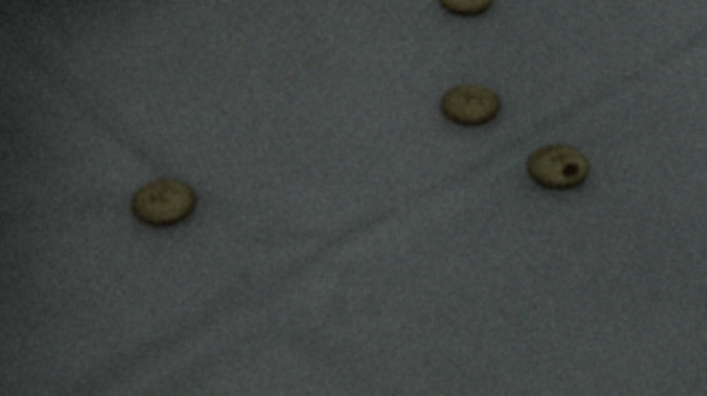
From the lens, pixel <585, 178> is about 22.6 inches away.
The distance from the camera to the beige disc at <559, 167> is 22.7 inches.
The direct distance between pixel <169, 222> and the beige disc at <559, 167> works out to 6.0 inches.
Pixel <169, 222> appears at a camera distance of 22.3 inches.
Pixel <535, 173> appears at a camera distance of 22.7 inches.
Pixel <489, 99> and pixel <565, 165> are 2.0 inches apart.
